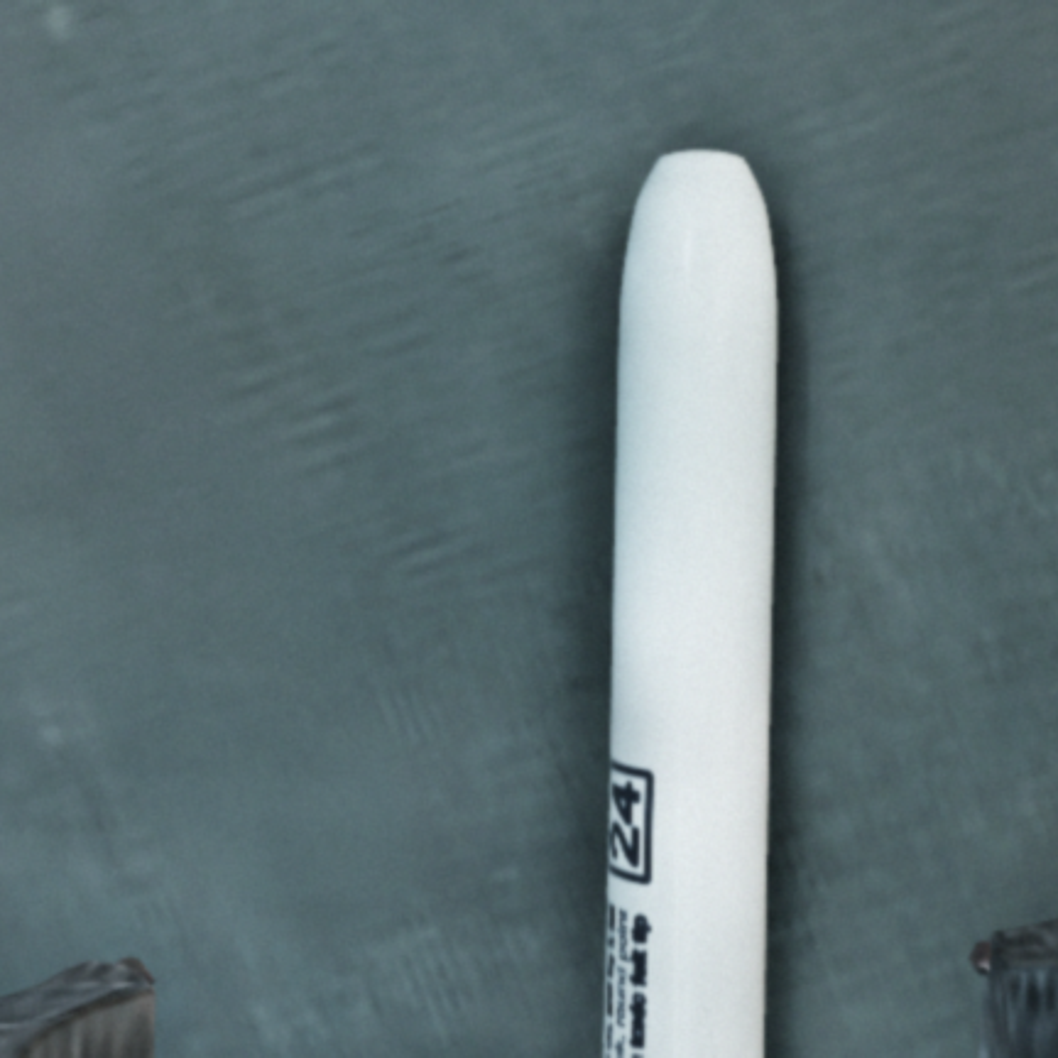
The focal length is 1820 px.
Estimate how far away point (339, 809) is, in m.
0.14
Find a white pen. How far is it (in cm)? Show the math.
Pixel: (664, 873)
Edge pixels: (612, 602), (770, 606)
Span in pixels = √((770 - 612)² + (606 - 602)²) = 158 px
Actual span ≈ 1.1 cm
Depth = focal length × actual span / span in pixels = 1820 × 1.1 / 158 = 12.7 cm
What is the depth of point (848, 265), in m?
0.14
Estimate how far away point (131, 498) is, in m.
0.14
